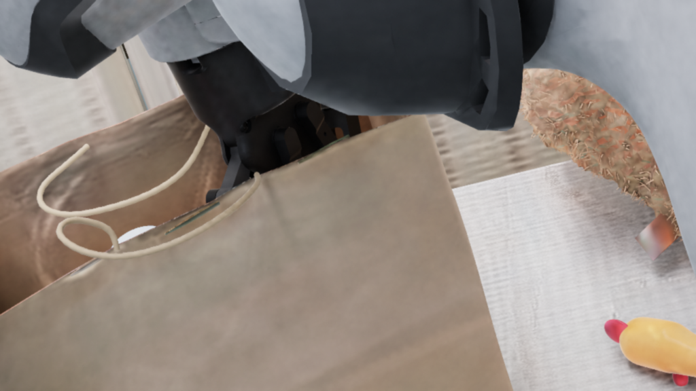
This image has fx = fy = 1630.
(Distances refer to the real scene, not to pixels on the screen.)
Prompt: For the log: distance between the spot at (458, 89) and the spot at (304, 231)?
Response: A string stretched from the spot at (458, 89) to the spot at (304, 231) would measure 0.542 m.

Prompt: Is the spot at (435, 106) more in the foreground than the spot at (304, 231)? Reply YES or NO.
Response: YES

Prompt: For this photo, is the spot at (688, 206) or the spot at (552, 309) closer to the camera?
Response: In this photo, of the spot at (688, 206) and the spot at (552, 309), the one closer to the camera is the spot at (688, 206).

